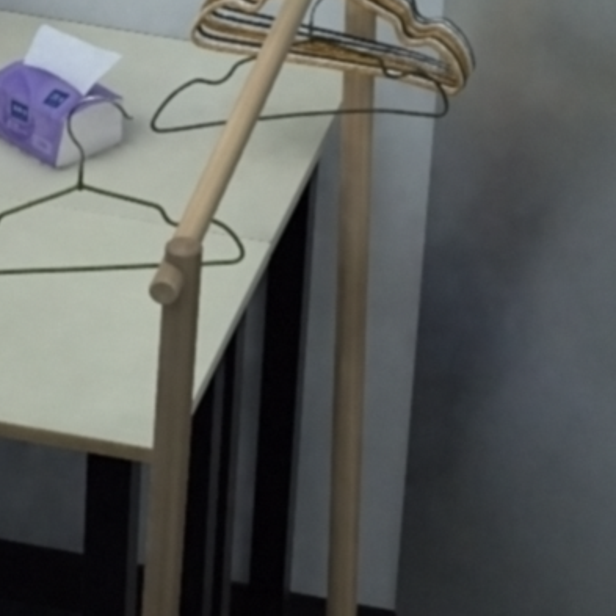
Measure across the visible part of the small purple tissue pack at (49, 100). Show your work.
Physical size ≈ 12.9 cm
Opposite edges: (22, 149), (83, 40)
Size in pixels = √((83 − 22)² + (149 − 40)²) = 125 px
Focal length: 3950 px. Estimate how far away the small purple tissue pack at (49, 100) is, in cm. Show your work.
Distance from the camera = focal length × physical size / size in pixels = 3950 × 12.9 / 125 = 407.6 cm
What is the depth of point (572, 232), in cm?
413.1
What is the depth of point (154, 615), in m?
3.395
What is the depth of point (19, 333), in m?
3.744
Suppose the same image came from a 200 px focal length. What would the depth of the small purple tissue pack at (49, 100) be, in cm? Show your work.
Distance from the camera = focal length × physical size / size in pixels = 200 × 12.9 / 125 = 20.6 cm
